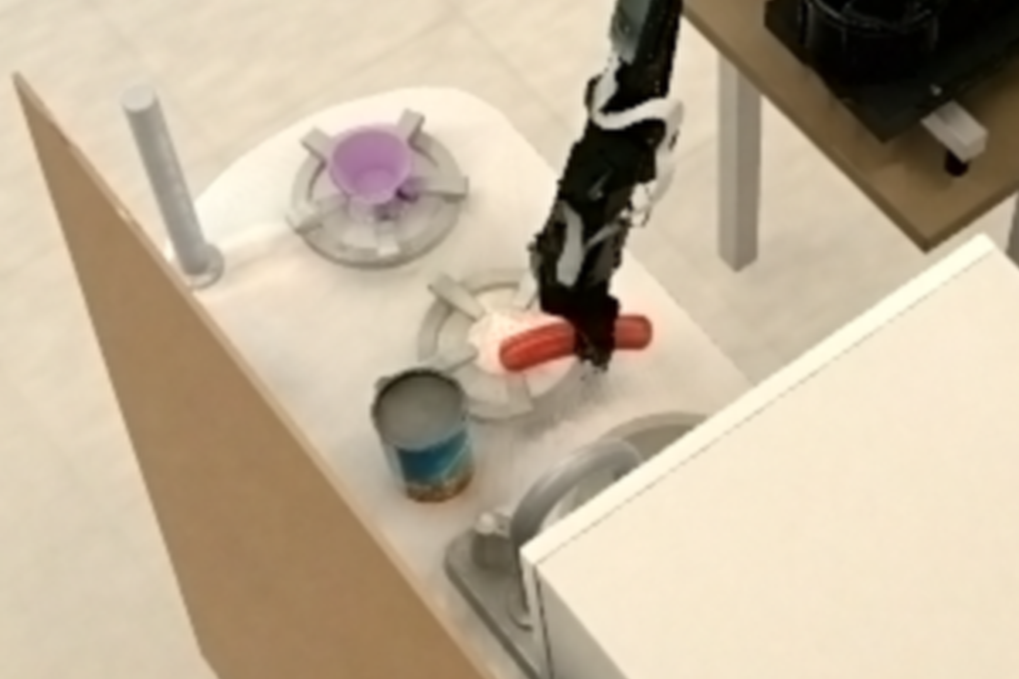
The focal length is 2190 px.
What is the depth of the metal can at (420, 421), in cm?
155.7
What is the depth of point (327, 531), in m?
1.253
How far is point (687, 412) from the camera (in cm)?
155.8
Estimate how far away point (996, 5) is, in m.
1.514
